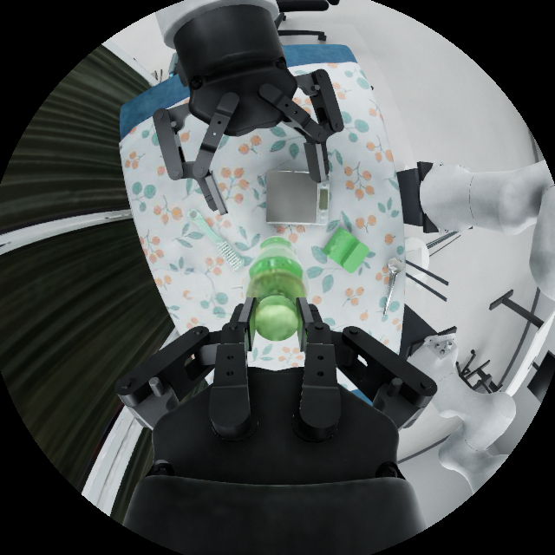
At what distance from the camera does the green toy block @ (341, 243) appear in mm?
The distance from the camera to the green toy block @ (341, 243) is 364 mm.

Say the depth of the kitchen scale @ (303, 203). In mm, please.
From the viewpoint of this photo, the kitchen scale @ (303, 203) is 356 mm away.

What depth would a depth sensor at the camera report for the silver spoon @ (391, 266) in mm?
The camera depth at the silver spoon @ (391, 266) is 409 mm.

